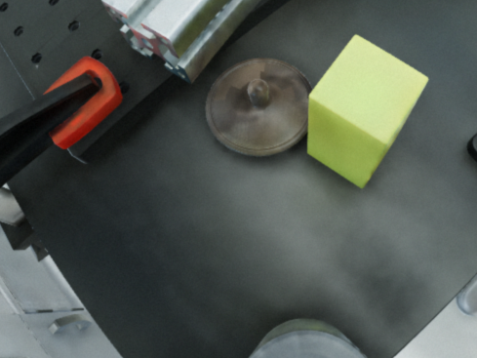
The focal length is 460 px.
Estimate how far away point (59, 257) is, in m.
0.194
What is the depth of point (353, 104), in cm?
14.6
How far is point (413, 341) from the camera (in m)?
0.859
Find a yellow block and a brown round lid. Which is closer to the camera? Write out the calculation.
Yellow block: at (342, 109), depth ≈ 14.5 cm
Brown round lid: at (271, 118), depth ≈ 19.8 cm
Compare the depths: 14.5 < 19.8
Closer to the camera: yellow block
